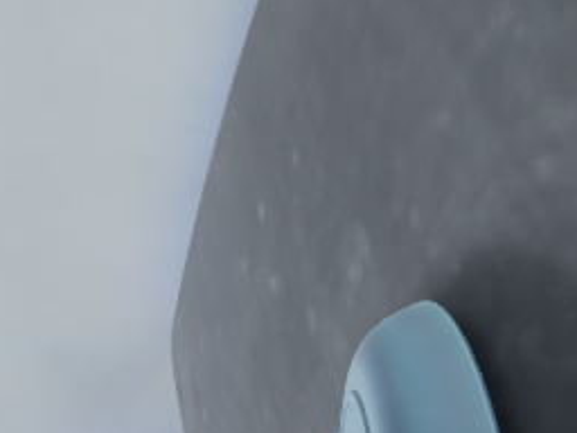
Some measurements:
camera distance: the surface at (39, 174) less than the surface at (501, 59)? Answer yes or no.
no
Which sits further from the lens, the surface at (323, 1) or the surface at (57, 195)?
Looks like the surface at (57, 195).
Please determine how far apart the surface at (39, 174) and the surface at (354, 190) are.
Best guess: 44.6cm.
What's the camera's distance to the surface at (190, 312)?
It's about 74.1cm away.
